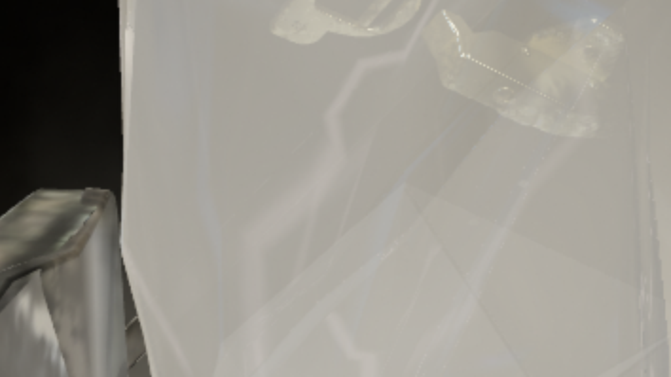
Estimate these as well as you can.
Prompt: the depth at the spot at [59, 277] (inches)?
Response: ~3.3 inches.

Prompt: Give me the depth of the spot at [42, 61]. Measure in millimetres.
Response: ~391 millimetres.

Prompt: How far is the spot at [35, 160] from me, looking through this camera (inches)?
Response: ~17.2 inches.

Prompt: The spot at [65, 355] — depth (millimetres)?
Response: ~88 millimetres.

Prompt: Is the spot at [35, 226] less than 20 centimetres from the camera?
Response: Yes.

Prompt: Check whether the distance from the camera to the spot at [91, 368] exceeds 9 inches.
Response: No.

